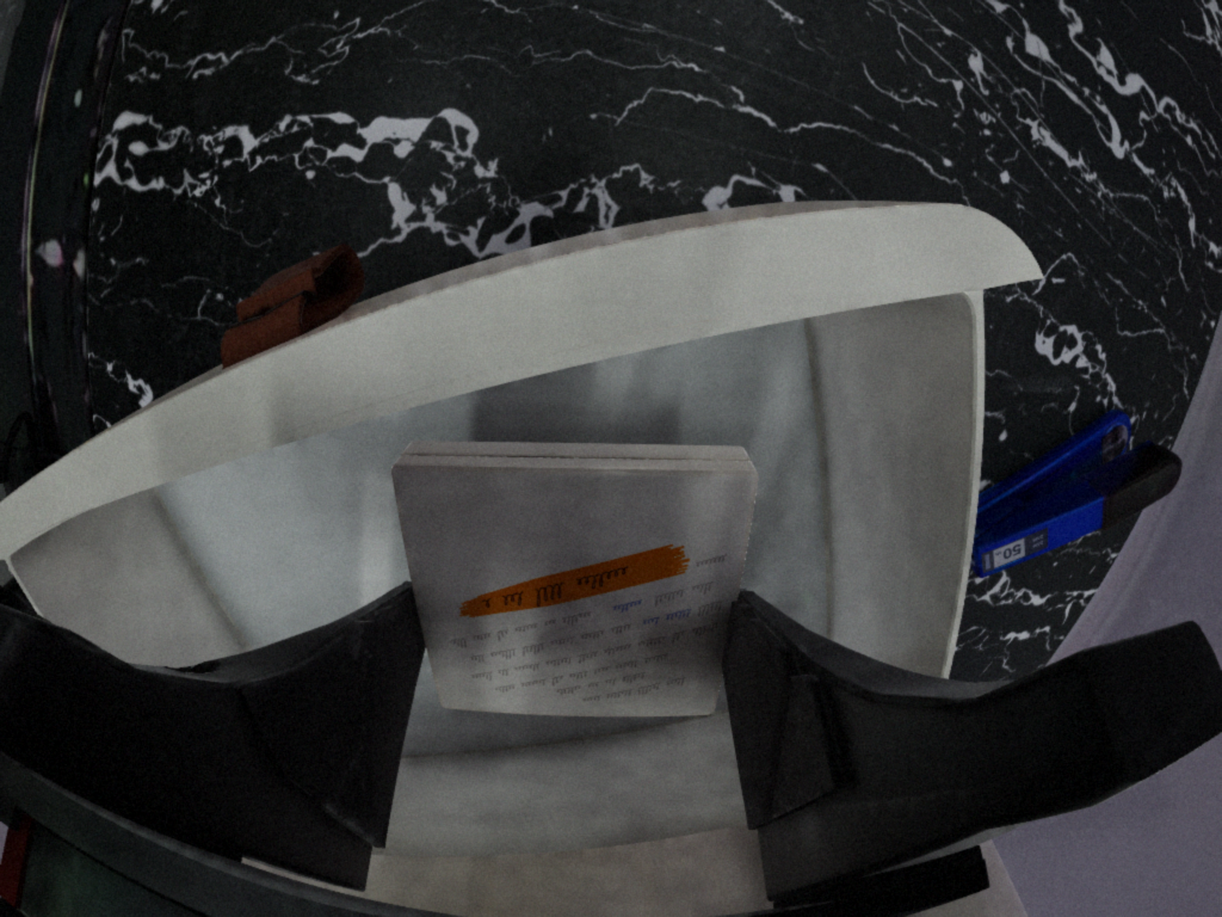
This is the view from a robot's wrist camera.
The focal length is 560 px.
Estimate the camera's range to the white square block.
A. 12.8 cm
B. 7.7 cm
Answer: A.
i wonder if the white square block is wider than 20 cm
A. Yes
B. No
Answer: B.
What's the distance from my viewpoint to the blue stapler?
A. 6.5 cm
B. 12.8 cm
C. 25.2 cm
Answer: C.
